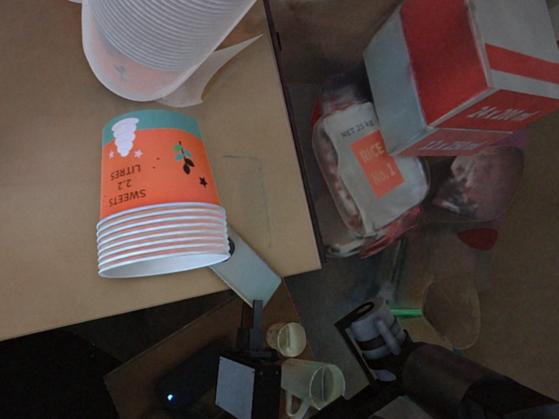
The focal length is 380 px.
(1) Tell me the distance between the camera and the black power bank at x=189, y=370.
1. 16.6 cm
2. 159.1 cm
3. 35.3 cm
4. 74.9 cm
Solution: 4
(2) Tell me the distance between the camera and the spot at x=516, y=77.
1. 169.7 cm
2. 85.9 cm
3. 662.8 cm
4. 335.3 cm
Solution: 2
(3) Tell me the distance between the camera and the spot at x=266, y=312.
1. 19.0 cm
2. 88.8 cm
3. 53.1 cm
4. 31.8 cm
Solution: 2
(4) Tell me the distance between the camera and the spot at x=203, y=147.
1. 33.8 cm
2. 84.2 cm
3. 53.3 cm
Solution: 3
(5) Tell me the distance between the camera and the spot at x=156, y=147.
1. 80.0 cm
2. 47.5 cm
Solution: 2
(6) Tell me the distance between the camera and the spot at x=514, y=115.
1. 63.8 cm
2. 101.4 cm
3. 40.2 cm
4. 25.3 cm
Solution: 2
